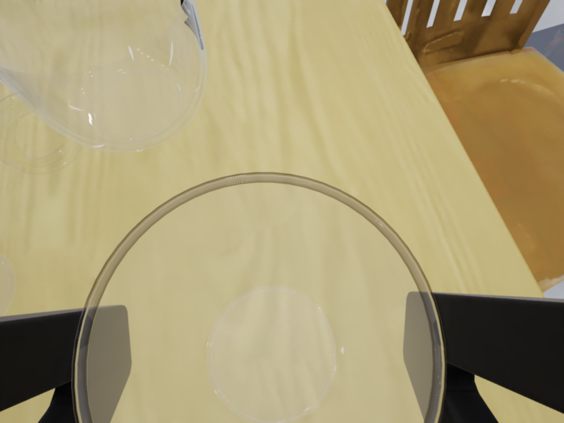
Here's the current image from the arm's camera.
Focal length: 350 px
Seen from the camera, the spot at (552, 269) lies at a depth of 509 mm.
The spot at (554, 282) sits 501 mm from the camera.
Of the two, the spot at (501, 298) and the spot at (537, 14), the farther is the spot at (537, 14).
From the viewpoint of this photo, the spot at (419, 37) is 619 mm away.
